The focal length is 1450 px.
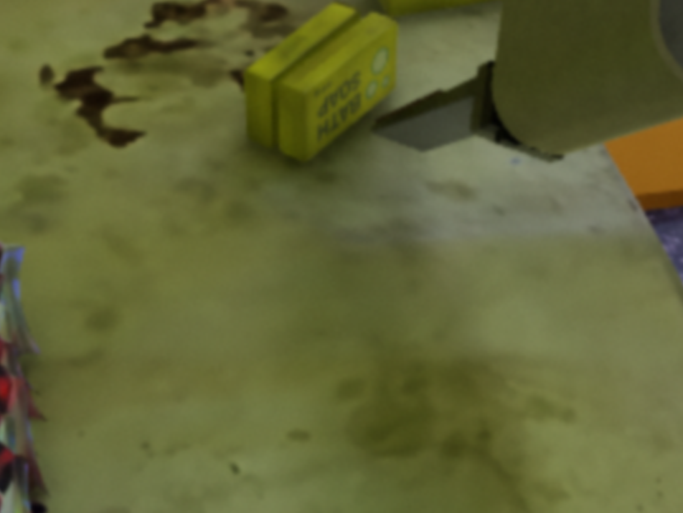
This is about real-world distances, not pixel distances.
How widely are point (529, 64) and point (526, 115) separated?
1.8 cm

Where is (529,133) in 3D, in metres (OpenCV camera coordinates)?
(0.064, -0.042, 0.501)

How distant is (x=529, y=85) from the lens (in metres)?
0.488

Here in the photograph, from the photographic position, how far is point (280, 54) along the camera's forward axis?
62.1 centimetres

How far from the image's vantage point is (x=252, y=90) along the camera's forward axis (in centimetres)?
61.7

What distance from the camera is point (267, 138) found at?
0.629 m

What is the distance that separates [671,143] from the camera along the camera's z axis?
2.159 metres

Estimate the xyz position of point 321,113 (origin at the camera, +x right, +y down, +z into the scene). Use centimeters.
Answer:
(-0.9, -6.1, 61.7)

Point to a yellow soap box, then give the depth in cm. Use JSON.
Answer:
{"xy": [262, 130], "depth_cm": 62.8}

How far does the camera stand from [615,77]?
455 mm

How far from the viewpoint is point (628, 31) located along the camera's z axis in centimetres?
44.5

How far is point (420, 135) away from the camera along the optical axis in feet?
1.927
